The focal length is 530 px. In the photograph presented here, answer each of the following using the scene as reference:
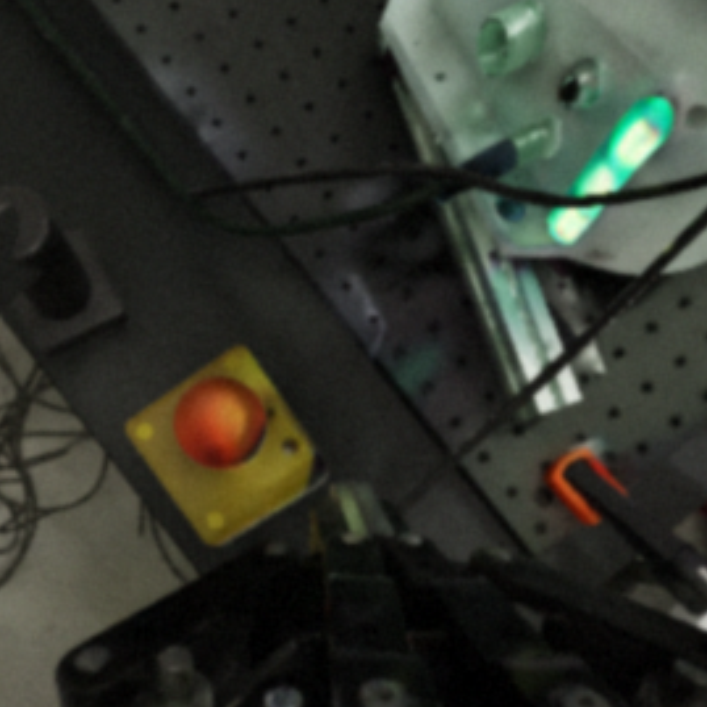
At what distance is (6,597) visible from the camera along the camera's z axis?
0.819 m

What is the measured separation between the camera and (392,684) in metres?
0.062

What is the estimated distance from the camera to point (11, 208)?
0.229 meters

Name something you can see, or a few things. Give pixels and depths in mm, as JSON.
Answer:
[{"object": "stop button", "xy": [195, 448], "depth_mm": 208}]

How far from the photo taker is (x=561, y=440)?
1.079 feet

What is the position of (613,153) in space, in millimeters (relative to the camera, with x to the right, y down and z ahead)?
(96, -69, 266)

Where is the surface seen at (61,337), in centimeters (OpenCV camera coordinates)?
(-16.9, -0.4, 28.2)

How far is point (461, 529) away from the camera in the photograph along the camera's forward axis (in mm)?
311

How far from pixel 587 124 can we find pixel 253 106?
7.22 inches

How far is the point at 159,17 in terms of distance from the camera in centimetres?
36.3

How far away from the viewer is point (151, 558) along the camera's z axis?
35.72 inches

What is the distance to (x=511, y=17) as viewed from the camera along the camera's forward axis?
0.280 m
